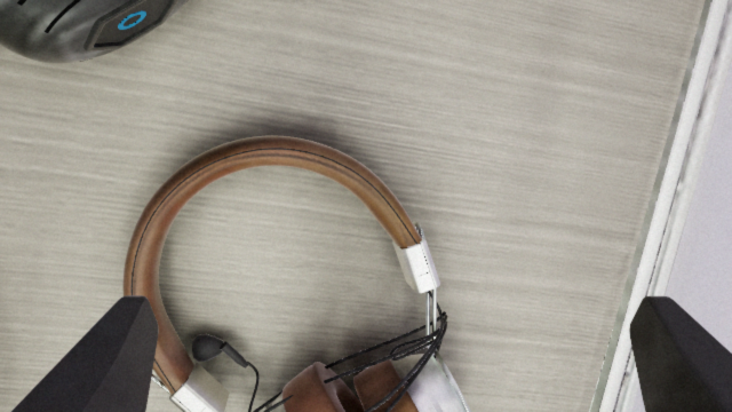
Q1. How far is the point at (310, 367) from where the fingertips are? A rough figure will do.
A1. approx 23 centimetres

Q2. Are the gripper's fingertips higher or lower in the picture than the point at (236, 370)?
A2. In the picture, the gripper's fingertips appear higher than the point at (236, 370).

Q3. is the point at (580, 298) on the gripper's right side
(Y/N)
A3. Y

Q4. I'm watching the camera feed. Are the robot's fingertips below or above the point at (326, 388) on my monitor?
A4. In the image, the robot's fingertips are above the point at (326, 388).

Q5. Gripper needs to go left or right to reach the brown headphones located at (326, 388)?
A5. Going by the photo, left.

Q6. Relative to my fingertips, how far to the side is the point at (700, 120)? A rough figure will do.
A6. Best guess: 22 centimetres right.

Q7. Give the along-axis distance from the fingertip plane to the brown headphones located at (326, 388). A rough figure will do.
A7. 9 centimetres or so.

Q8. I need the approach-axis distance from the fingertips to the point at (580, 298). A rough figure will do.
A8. 17 centimetres along the approach axis.

